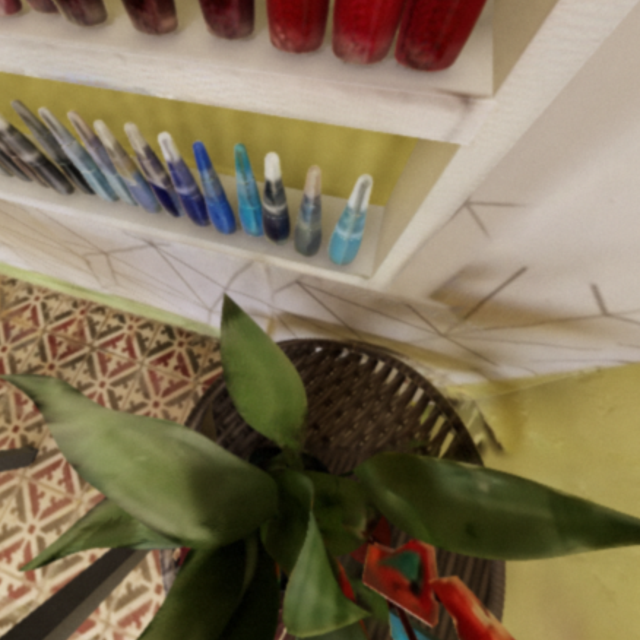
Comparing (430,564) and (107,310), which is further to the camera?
(107,310)

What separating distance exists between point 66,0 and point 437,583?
42.6cm

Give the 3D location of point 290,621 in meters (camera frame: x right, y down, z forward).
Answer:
(-0.020, 0.130, 0.158)

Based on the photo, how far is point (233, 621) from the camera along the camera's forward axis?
0.904 feet

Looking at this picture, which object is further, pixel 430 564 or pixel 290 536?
pixel 430 564

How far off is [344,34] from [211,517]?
28.6cm

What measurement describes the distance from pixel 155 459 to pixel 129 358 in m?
0.969

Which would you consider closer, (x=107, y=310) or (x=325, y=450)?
(x=325, y=450)

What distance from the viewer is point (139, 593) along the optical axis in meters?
0.855

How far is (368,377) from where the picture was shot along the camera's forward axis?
0.581m

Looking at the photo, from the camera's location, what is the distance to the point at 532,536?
227mm

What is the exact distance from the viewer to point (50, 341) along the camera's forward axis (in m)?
0.947

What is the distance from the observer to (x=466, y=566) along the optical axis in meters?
0.536

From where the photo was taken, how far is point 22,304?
95.7cm

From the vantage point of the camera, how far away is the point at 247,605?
11.42 inches

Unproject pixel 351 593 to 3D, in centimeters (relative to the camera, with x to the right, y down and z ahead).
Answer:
(1.3, 19.5, 26.7)

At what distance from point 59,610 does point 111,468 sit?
1.494 feet
